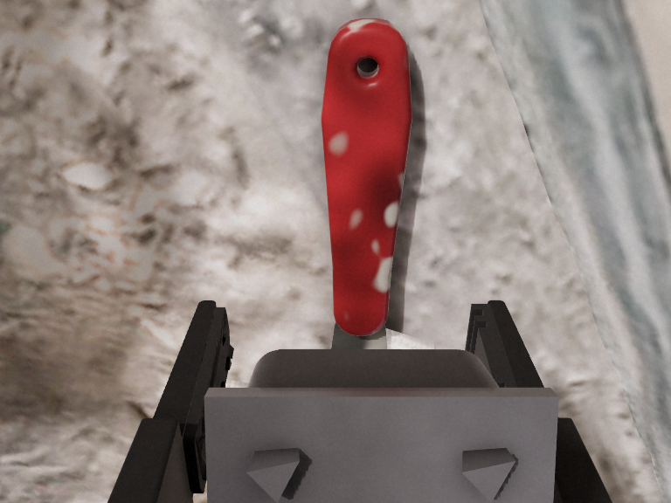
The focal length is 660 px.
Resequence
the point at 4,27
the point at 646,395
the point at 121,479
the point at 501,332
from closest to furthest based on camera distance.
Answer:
the point at 121,479 → the point at 501,332 → the point at 4,27 → the point at 646,395

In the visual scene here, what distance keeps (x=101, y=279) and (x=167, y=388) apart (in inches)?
4.57

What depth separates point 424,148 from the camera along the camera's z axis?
0.200 meters

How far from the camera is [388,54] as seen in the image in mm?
175

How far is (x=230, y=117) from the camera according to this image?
0.648 ft

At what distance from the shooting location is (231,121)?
7.81 inches

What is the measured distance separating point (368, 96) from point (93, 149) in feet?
0.287

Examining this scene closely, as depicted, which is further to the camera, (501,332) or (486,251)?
(486,251)

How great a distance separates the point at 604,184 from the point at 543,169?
1.8 cm

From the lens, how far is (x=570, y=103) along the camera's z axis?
183mm

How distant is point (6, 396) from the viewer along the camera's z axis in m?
0.250

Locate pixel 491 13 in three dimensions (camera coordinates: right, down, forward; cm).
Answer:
(4.2, -6.5, 17.8)

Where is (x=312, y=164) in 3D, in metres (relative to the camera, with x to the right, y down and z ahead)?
(-0.007, -0.027, 0.202)

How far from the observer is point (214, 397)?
0.050m

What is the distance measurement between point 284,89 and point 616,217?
10.7 centimetres

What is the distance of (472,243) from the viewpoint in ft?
0.708

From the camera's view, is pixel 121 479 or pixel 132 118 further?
pixel 132 118
